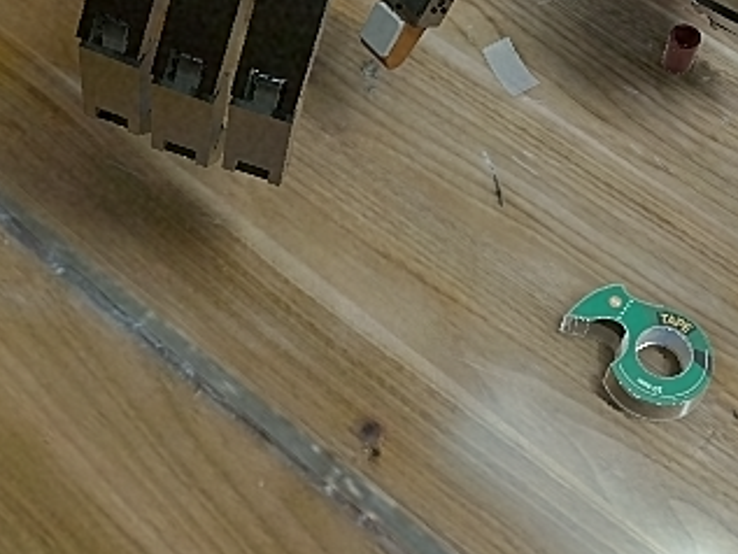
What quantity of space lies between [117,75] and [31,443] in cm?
22.5

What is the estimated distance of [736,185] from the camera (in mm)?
745

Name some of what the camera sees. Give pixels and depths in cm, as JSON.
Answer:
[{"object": "green tape", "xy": [694, 343], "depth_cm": 67.8}]

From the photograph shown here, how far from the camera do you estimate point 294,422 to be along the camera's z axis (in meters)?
0.689

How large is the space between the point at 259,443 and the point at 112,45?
23.6 centimetres

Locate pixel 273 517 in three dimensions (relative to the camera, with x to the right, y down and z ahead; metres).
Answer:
(-0.051, 0.127, 0.667)

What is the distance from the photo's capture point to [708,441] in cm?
68.1

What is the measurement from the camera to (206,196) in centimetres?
75.0

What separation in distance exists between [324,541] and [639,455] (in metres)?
0.172

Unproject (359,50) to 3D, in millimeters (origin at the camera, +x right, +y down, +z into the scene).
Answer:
(-6, -145, 793)

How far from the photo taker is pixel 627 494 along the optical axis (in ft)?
2.196

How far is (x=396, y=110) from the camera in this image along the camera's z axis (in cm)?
77.3

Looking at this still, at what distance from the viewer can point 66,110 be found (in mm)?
779

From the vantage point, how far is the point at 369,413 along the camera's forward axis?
690mm
